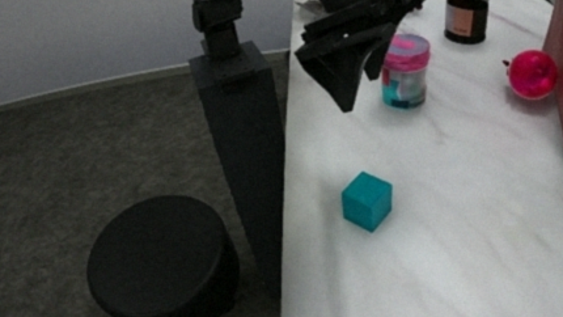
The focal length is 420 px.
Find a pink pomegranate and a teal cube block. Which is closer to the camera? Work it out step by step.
Pink pomegranate: at (532, 74), depth ≈ 56.4 cm
Teal cube block: at (356, 197), depth ≈ 43.5 cm
Depths: 43.5 < 56.4
Answer: teal cube block
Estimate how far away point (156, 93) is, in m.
2.16
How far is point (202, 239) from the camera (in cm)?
110.9
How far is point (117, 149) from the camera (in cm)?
181.1
